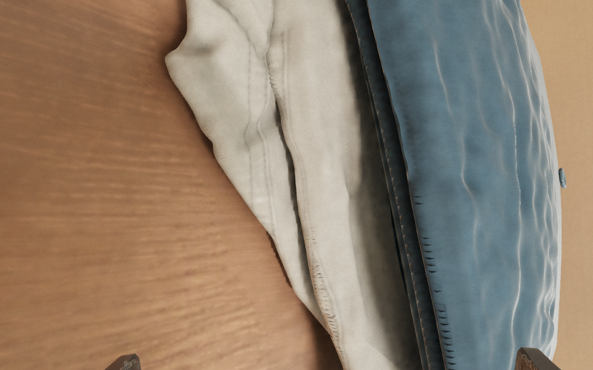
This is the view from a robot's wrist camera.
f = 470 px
Estimate the distance from the camera to the point at column 485, row 354.
1. 17.6 cm
2. 36.3 cm
3. 75.0 cm
-> 1
Verify: the point at column 533, row 107 has smaller depth from the camera than the point at column 562, row 303.
1. No
2. Yes
-> 2
Is the point at column 544, row 292 in front of the point at column 535, row 29, as seen from the camera?
1. No
2. Yes
-> 2
Depth to the point at column 543, row 255, please.
1. 21.8 cm
2. 89.5 cm
3. 44.2 cm
-> 1
What is the Euclidean distance between the point at column 533, row 107 and the point at column 544, row 292?
1. 9.1 cm
2. 19.1 cm
3. 4.4 cm
4. 2.1 cm
-> 1
